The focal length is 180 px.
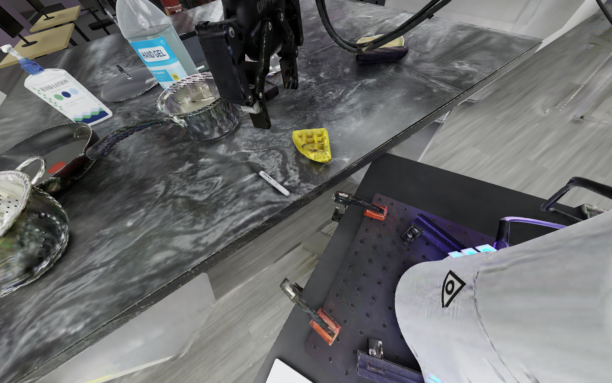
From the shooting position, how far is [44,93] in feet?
1.638

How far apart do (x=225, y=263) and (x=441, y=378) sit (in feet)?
4.733

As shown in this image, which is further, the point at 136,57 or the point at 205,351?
the point at 205,351

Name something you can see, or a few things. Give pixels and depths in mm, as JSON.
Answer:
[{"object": "large glass lid", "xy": [121, 85], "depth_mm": 659}, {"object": "white lotion bottle", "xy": [64, 87], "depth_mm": 511}, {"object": "steel saucepan", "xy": [184, 110], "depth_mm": 497}]

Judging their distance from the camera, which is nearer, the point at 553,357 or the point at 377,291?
the point at 553,357

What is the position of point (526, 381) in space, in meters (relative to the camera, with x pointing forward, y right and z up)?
(0.106, 0.130, -0.112)

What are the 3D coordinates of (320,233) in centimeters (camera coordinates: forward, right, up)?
(140.2, 11.0, -33.0)

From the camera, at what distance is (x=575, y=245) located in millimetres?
89

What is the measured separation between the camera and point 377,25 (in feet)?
2.472

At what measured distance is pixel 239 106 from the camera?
55.5 centimetres

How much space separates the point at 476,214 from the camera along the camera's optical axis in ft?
1.154

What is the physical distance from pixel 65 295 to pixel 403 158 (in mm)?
715

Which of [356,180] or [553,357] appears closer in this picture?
[553,357]

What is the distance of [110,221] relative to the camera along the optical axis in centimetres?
37.9

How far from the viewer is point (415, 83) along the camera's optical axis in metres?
0.510

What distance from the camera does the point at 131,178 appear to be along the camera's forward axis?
17.35 inches

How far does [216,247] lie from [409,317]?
1.019 feet

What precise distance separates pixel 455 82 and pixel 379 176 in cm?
35.6
